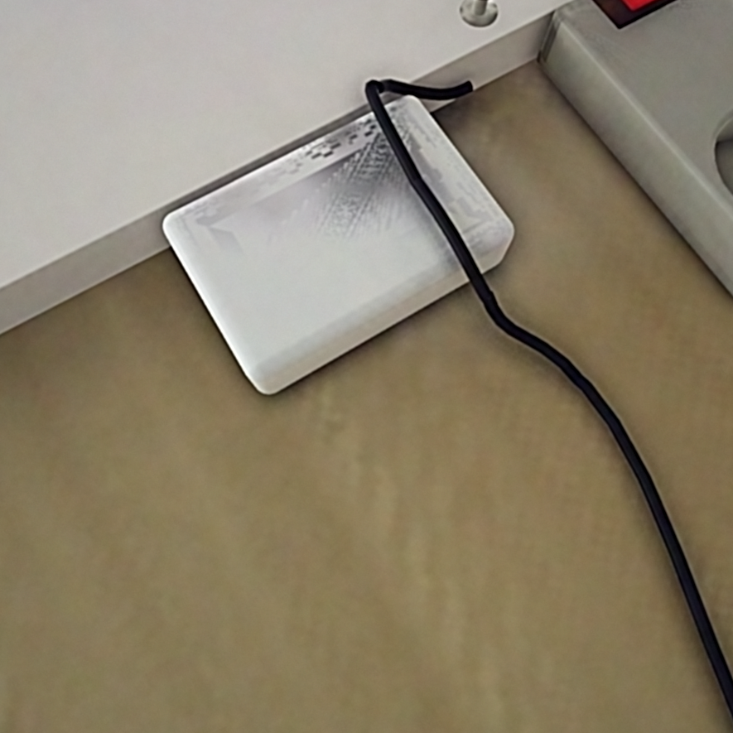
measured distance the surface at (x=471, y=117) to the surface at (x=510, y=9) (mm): 31
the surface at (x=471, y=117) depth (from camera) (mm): 180
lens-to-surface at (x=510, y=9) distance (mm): 169
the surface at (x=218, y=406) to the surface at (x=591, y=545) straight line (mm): 104
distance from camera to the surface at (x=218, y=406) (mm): 155
